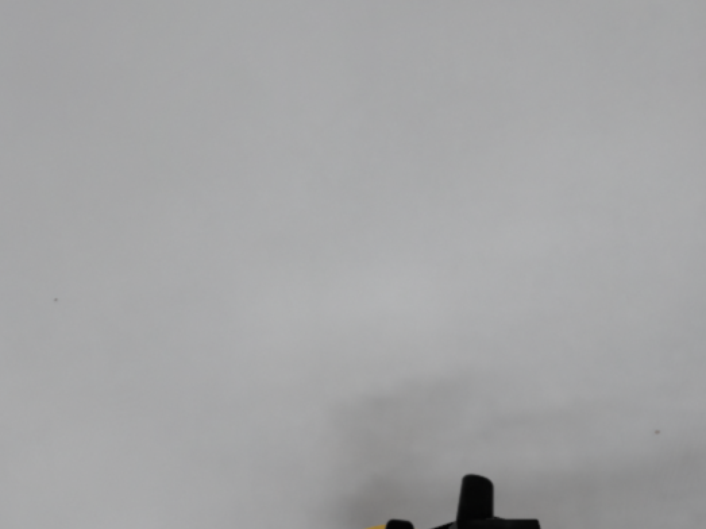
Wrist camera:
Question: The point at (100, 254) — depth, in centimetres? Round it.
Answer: 15 cm

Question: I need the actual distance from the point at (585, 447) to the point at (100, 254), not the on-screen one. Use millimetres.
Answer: 208 mm

